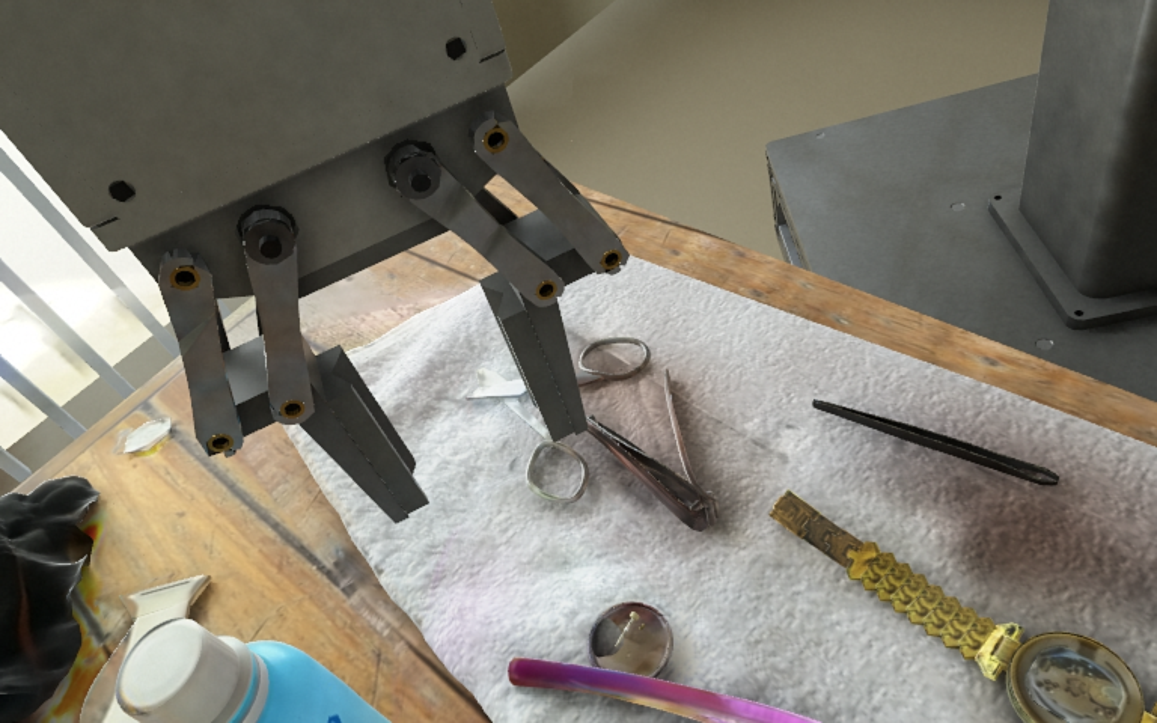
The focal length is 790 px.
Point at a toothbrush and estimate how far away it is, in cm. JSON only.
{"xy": [663, 690], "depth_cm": 22.2}
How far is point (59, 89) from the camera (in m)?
0.14
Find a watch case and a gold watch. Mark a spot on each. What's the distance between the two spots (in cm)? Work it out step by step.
Watch case: pixel (657, 640), depth: about 24.1 cm
Gold watch: pixel (1043, 686), depth: about 20.1 cm
Difference in the image plane: about 9.4 cm
Depth difference = 24.1 - 20.1 = 4.0 cm
Distance = sqrt(difference in the image plane^2 + depth difference^2) = sqrt(9.4^2 + 4.0^2) = 10.2 cm
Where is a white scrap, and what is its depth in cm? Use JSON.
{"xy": [137, 442], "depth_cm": 40.4}
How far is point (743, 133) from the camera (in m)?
1.69
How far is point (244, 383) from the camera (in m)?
0.20
